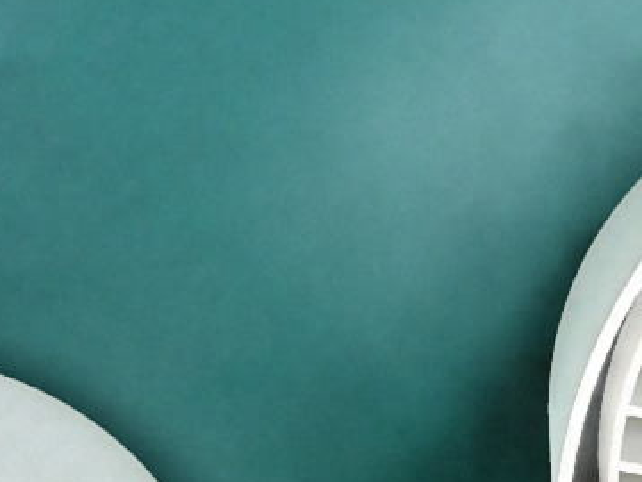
**Not the pixel distance, the real one: how far is the point at column 578, row 266 from the point at column 164, row 338? Roughly is fine.**
9 centimeters

**How far away from the viewer does the point at column 482, row 318 sit? Roughly is fine.**
18 centimeters

**Between the point at column 569, row 254 and the point at column 47, row 109, what's the distance? Roughly is fine.**
11 centimeters

**depth from camera for the point at column 569, row 254
Roughly is fine.**
17 centimeters

**Based on this photo, what's the distance between the point at column 139, row 290 and the point at column 229, row 407? Roughly is fine.**
3 centimeters

